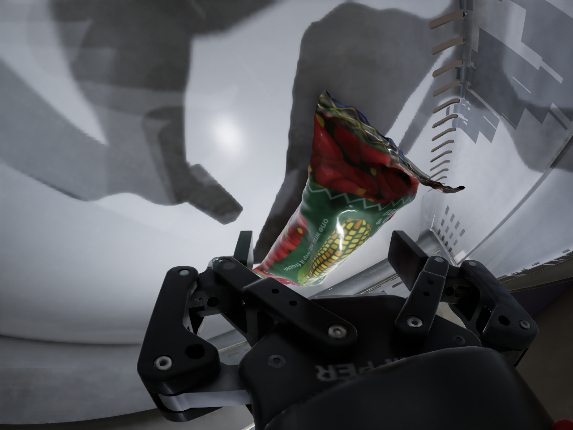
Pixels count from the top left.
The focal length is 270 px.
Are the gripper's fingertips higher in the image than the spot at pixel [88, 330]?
Yes.
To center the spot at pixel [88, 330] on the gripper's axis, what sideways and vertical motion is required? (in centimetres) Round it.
To line the gripper up with the spot at pixel [88, 330] in its own frame, it should move 26 cm to the left and 15 cm down.
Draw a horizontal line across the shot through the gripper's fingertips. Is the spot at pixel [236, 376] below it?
Yes.
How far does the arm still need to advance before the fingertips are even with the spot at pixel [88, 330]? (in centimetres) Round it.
Estimated 4 cm.
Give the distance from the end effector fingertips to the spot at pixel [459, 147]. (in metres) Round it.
Distance is 0.13 m.
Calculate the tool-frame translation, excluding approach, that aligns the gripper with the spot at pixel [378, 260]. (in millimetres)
The gripper should go 139 mm to the right and 146 mm down.
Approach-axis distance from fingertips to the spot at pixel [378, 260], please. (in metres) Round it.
Around 0.21 m to go.
